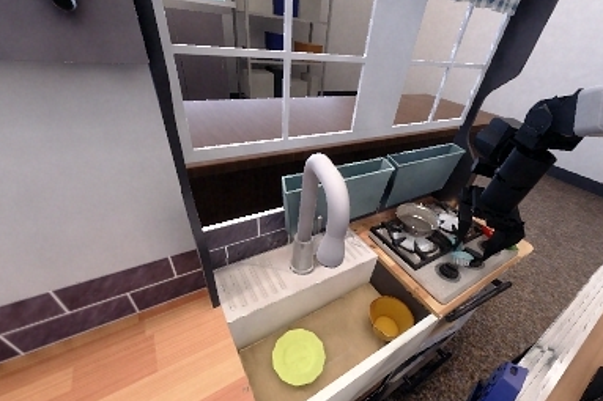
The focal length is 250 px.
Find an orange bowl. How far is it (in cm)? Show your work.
Position in the image: (386, 324)
Edge pixels: (372, 325), (407, 307)
Apparent span = sqrt((407 - 372)^2 + (325 - 307)^2) = 39 px
True span ≈ 7.9 cm
Depth = focal length * true span / apparent span = 250 * 7.9 / 39 = 50.6 cm
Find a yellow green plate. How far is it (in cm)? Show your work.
Position in the image: (290, 354)
Edge pixels: (272, 356), (325, 356)
Apparent span = 325 - 272 = 53 px
True span ≈ 9.3 cm
Depth = focal length * true span / apparent span = 250 * 9.3 / 53 = 43.9 cm
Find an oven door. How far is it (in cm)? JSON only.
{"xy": [411, 386], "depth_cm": 70.2}
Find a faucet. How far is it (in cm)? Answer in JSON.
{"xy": [328, 246], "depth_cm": 30.5}
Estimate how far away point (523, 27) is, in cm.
50.0
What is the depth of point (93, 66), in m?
0.217
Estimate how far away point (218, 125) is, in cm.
65.9
